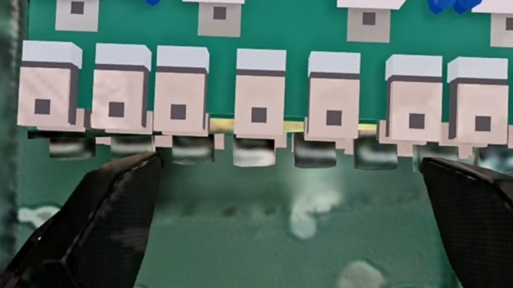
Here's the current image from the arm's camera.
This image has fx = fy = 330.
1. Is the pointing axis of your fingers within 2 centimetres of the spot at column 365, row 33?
no
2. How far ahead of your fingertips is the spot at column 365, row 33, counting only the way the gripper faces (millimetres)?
Looking down the gripper's axis, the fingertips are behind the spot at column 365, row 33 by 21 millimetres.
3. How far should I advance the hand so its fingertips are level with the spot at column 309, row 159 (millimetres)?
The approach-axis offset between the TCP and the spot at column 309, row 159 is 8 millimetres.
